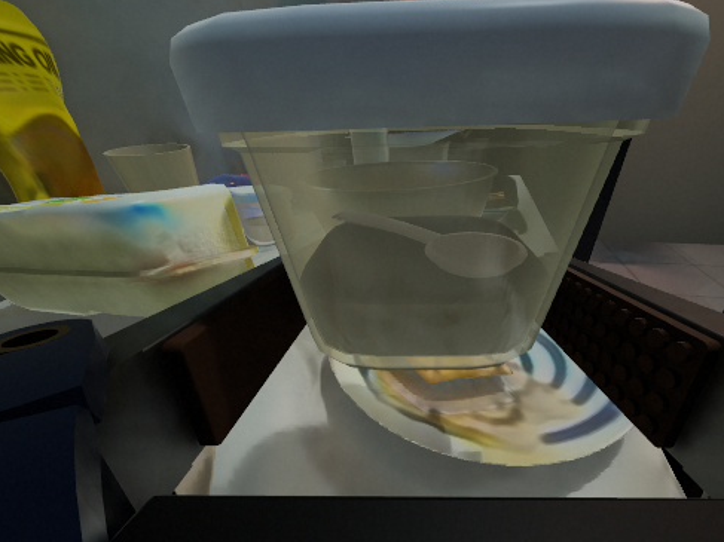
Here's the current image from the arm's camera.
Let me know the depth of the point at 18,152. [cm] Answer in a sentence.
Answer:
The depth is 33.2 cm.
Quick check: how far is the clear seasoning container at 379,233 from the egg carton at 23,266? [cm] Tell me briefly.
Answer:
32.6 cm or so.
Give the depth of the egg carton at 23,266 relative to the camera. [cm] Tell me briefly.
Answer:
25.8 cm from the camera.
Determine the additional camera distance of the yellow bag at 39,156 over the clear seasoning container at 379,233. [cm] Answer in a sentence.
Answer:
That's about 29.3 cm.
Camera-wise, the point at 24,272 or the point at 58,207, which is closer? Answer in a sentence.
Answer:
Pretty sure it's the point at 58,207.
